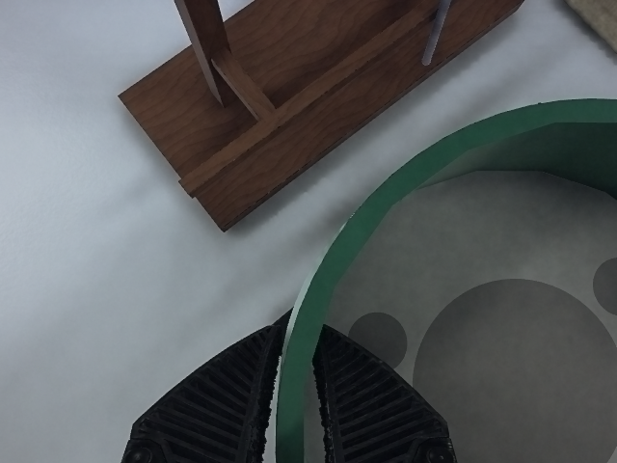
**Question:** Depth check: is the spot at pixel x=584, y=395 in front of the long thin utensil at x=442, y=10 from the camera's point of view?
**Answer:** Yes

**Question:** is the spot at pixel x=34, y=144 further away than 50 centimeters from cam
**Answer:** No

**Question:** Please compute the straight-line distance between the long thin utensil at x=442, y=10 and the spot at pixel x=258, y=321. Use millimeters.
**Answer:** 168 millimeters

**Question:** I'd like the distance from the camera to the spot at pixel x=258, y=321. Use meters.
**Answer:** 0.242 meters

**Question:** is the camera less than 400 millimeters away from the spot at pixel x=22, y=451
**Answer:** Yes

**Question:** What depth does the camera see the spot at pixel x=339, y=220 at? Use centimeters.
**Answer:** 25.1 centimeters

